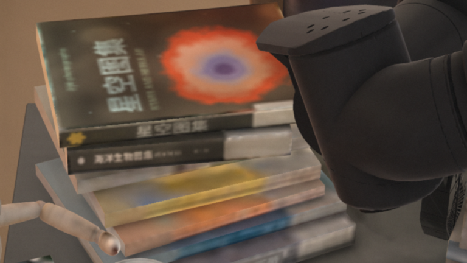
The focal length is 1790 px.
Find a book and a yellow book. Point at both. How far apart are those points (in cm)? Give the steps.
Book: at (177, 229), depth ≈ 161.0 cm
Yellow book: at (173, 188), depth ≈ 162.8 cm
Offset across the image ≈ 3.7 cm
Depth offset = 162.8 - 161.0 = 1.8 cm
Distance = √(offset across the image² + depth offset²) = √(3.7² + 1.8²) = 4.1 cm
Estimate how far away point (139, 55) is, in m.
1.645
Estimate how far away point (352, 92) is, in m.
1.159
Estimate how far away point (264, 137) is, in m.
1.594
